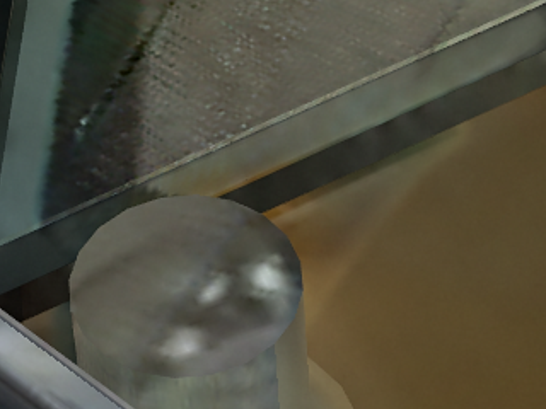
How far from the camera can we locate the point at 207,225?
870mm

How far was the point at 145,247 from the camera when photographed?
2.845ft

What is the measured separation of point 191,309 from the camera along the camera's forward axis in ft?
2.812

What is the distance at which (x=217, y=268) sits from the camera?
0.863m

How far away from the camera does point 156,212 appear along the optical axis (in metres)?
0.873

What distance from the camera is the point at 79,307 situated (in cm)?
85.8

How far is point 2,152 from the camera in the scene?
1000 millimetres

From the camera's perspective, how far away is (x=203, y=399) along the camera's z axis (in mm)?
852
